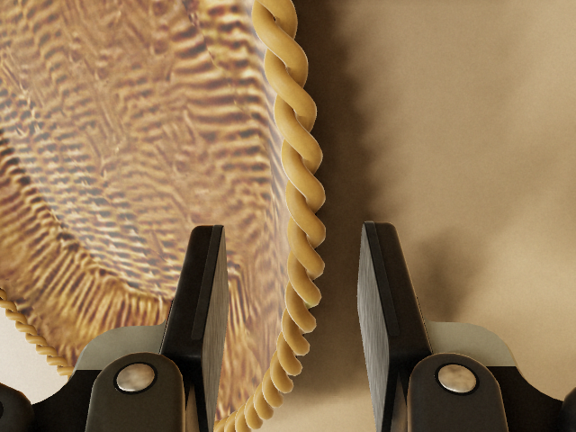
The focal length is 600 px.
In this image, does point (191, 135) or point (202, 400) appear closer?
point (202, 400)

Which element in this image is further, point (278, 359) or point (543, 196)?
point (278, 359)

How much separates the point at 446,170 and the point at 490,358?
61 millimetres

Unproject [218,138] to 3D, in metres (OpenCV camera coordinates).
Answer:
(-0.022, -0.024, 0.184)

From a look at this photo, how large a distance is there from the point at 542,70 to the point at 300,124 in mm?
48

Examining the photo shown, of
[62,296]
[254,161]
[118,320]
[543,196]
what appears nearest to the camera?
[543,196]

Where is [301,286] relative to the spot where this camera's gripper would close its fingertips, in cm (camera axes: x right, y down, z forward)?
(0.2, 0.6, 0.6)

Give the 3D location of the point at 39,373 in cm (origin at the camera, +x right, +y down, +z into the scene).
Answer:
(-18.8, 11.9, 45.0)

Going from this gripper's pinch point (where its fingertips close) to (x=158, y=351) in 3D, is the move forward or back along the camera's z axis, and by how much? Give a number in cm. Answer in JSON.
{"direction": "back", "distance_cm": 3.3}

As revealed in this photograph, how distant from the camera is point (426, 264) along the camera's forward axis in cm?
15.5

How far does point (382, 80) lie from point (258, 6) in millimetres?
44

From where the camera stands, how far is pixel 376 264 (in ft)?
0.339

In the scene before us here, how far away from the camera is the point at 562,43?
0.111m

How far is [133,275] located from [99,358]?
178mm

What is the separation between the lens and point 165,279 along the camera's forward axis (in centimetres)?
24.5

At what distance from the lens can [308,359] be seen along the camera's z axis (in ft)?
0.684

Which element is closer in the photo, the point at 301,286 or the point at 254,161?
the point at 301,286

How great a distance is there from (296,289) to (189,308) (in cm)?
4.0

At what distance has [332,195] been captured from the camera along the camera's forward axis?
168mm

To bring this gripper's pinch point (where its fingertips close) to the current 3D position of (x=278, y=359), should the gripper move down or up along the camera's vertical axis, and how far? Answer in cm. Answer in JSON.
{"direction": "down", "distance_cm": 2.7}

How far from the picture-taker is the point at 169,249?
23.2 cm

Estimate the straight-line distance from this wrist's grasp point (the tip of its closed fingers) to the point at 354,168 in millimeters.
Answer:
44

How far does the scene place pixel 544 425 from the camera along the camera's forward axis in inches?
3.07

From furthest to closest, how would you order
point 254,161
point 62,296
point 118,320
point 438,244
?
point 62,296 → point 118,320 → point 254,161 → point 438,244

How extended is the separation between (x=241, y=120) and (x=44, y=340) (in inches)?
7.00

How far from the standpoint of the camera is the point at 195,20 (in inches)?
6.64

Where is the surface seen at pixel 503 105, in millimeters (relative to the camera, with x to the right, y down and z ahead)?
(45, -23, 124)
